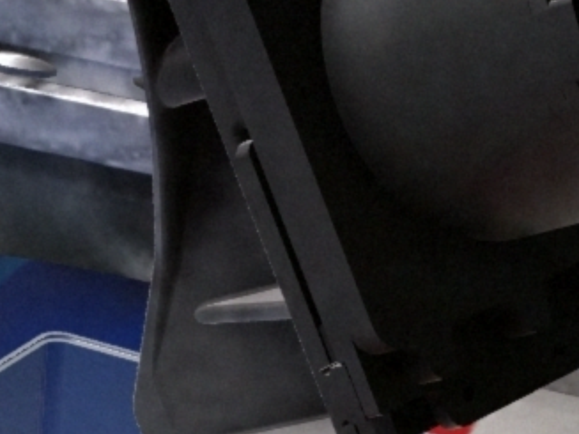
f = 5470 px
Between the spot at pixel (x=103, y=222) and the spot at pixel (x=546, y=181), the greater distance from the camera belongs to the spot at pixel (x=103, y=222).
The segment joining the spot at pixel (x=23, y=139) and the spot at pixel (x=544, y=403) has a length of 4.6 inches.
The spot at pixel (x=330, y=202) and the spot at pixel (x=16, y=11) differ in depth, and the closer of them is the spot at pixel (x=330, y=202).
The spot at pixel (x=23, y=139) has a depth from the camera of 43.0 inches.
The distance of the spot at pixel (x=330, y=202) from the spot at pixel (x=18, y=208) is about 13.3 inches.
